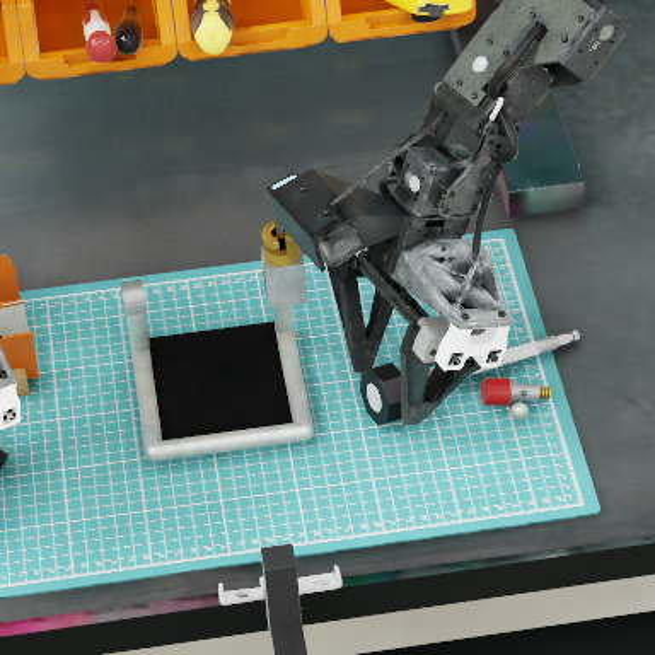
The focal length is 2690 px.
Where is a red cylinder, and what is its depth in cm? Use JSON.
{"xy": [495, 396], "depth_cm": 180.2}
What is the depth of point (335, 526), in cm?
173.4
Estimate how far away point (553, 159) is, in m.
1.984
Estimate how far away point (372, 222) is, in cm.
166.8
